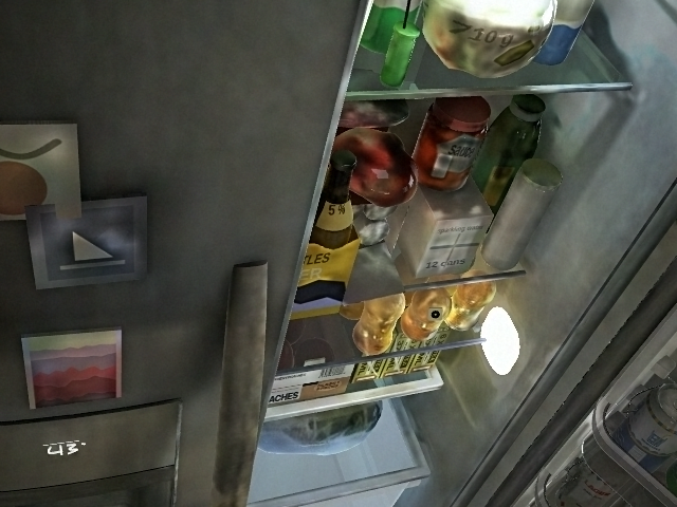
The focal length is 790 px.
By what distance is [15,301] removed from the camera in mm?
507

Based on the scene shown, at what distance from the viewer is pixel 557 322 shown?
1.064 m

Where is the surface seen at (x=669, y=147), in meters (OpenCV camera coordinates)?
(0.352, -0.113, 0.845)

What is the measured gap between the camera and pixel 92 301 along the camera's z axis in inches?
20.71

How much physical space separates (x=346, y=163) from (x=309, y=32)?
1.354 ft

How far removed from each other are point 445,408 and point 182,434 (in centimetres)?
79.7

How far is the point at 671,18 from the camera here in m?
0.831

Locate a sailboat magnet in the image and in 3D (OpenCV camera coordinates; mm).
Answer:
[89,259], at (-154, 4, 490)

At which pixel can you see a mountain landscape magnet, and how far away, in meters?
[94,361], 0.571 meters

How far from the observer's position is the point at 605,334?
1.176 metres

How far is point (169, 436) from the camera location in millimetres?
691

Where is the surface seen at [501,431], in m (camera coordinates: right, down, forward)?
(0.254, 0.277, 1.235)

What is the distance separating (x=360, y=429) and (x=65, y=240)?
103.1 cm

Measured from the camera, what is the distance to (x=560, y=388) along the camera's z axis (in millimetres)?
1294

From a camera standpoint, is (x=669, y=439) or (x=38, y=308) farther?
(x=669, y=439)

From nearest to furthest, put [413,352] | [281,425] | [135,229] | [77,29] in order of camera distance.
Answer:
1. [77,29]
2. [135,229]
3. [413,352]
4. [281,425]

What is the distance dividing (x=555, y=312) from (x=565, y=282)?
47 millimetres

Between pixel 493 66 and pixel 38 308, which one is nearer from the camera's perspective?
pixel 38 308

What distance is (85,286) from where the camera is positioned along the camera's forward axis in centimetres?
51.3
